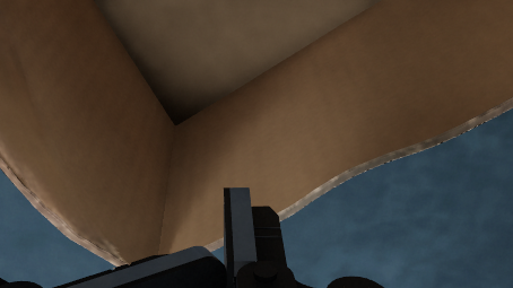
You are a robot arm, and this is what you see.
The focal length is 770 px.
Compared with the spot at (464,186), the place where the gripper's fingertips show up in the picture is lower.
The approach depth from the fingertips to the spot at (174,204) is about 0.120 metres.
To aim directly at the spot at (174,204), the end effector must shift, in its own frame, down.
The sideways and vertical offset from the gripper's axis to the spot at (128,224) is 0.040 metres left and 0.053 metres down.
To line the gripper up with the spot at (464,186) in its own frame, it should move 0.134 metres right and 0.105 metres down.
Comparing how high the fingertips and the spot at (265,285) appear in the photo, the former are higher.
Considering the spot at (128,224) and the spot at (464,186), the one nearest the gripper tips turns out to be the spot at (128,224).
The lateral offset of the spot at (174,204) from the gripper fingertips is 0.024 metres left.
